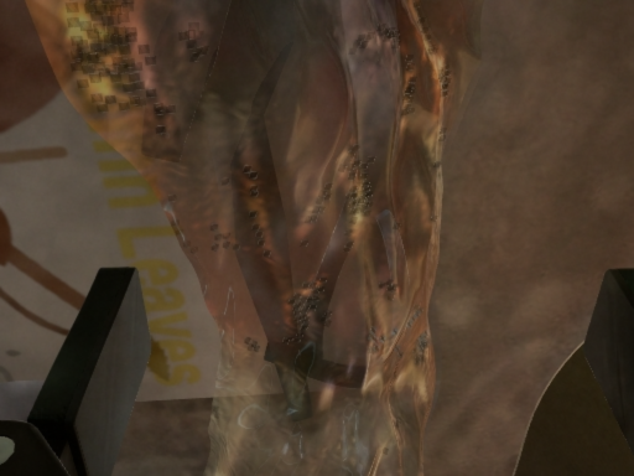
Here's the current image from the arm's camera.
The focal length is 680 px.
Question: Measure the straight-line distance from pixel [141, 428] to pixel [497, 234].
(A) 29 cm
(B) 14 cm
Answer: (B)

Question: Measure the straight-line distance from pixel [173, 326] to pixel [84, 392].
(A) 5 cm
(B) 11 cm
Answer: (B)

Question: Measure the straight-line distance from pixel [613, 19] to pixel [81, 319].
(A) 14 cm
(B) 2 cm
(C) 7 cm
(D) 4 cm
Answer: (A)

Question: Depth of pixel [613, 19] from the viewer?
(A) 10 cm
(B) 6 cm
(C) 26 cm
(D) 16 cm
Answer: (D)

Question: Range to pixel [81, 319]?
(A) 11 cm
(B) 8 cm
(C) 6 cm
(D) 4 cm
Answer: (A)

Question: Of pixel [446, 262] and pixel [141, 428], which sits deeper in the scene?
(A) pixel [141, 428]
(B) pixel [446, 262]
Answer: (A)

